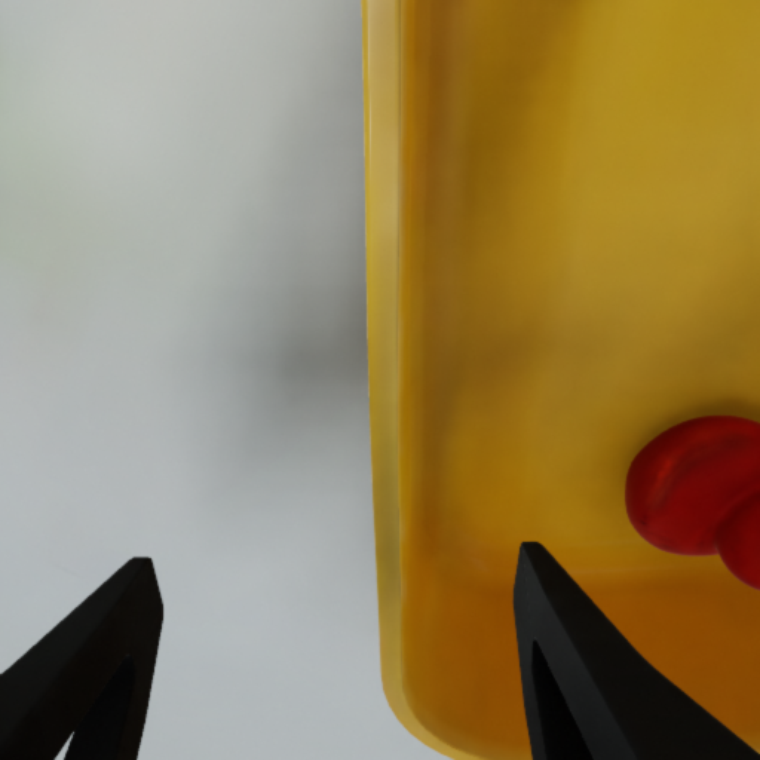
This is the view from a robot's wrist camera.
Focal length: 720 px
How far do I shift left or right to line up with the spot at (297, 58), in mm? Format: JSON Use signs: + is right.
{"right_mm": -10}
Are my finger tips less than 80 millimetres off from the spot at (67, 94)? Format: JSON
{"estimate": false}
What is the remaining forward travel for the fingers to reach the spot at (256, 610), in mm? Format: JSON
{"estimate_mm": 82}
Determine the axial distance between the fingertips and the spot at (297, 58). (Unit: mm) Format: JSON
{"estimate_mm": 83}
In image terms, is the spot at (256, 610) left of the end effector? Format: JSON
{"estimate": true}
